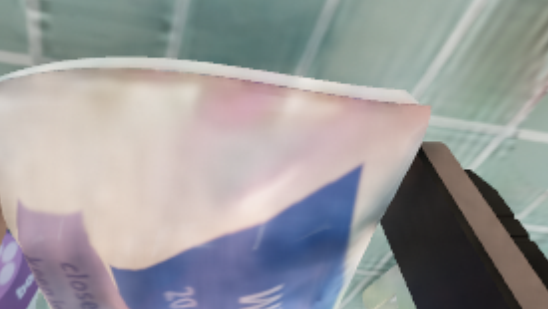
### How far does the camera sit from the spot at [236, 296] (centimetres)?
7.6 centimetres

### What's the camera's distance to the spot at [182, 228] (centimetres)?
6.4 centimetres

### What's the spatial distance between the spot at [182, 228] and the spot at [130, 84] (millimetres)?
24 millimetres

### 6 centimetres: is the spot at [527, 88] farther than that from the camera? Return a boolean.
True

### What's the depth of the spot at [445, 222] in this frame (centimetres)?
7.5 centimetres

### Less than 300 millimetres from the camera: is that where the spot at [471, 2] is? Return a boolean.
True

